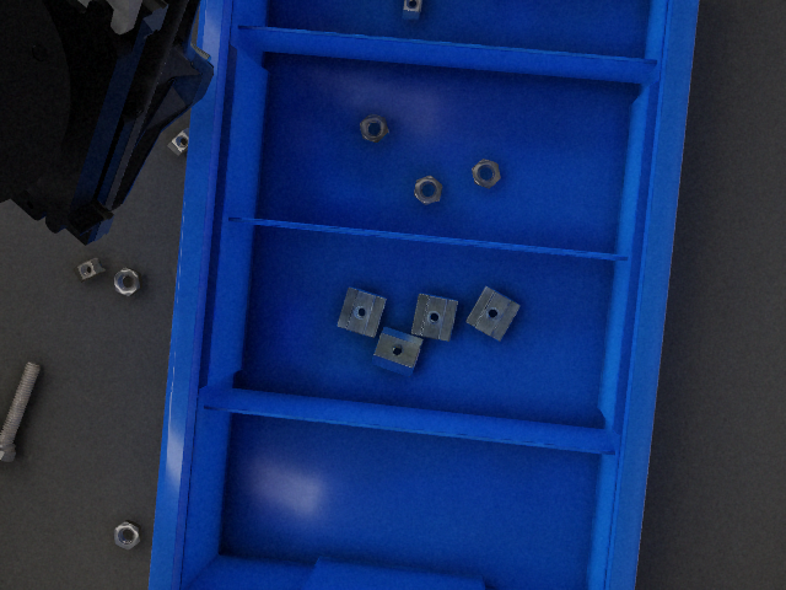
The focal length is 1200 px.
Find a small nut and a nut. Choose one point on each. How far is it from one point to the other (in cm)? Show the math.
Small nut: at (371, 321), depth: about 56.5 cm
Nut: at (491, 323), depth: about 55.8 cm
Offset across the image: about 5.6 cm
Depth offset = 56.5 - 55.8 = 0.7 cm
Straight-line distance = sqrt(offset across the image^2 + depth offset^2) = sqrt(5.6^2 + 0.7^2) = 5.6 cm
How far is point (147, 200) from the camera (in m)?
0.586
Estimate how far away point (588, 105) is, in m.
0.559
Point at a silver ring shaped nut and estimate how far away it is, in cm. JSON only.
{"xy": [419, 189], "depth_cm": 56.3}
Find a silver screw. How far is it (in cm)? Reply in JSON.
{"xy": [10, 452], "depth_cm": 58.8}
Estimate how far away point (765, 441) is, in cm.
56.4
